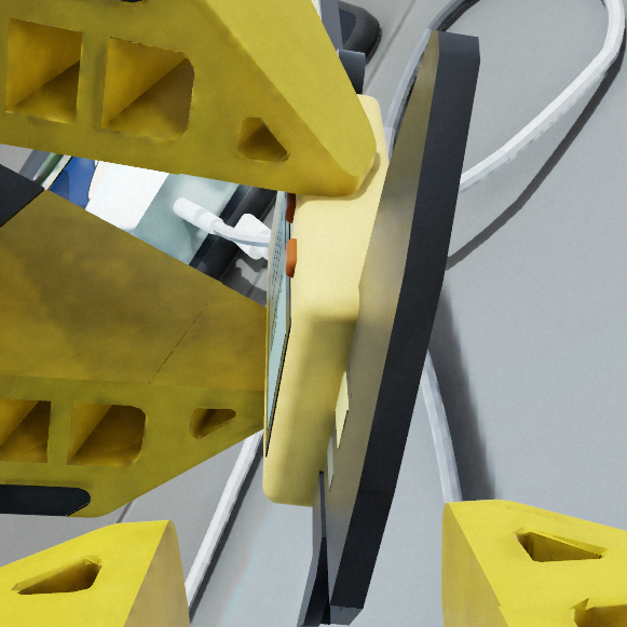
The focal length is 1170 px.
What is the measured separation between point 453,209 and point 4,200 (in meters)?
0.11

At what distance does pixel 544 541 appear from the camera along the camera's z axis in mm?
84

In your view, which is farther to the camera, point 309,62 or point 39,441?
point 39,441

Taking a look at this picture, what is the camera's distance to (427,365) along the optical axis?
29.3 centimetres

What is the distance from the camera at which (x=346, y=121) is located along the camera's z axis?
148mm

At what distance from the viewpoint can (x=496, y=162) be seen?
0.29 m

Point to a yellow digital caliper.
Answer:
[336, 264]

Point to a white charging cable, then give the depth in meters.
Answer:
(586,83), 0.291 meters

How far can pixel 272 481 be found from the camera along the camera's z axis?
13.7cm

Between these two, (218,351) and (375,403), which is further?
(218,351)

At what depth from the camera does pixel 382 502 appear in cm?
11.1

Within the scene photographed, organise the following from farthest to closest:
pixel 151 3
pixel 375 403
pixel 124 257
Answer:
pixel 124 257 → pixel 151 3 → pixel 375 403

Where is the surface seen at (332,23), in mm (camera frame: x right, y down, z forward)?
(4, -54, 219)

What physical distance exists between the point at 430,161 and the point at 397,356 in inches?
0.69

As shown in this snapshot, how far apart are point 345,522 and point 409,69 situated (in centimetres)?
27.1

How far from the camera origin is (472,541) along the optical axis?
8.3 centimetres

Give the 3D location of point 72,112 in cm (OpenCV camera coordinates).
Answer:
(-2.8, -2.3, 13.7)

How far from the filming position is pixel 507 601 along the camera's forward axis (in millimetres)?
73
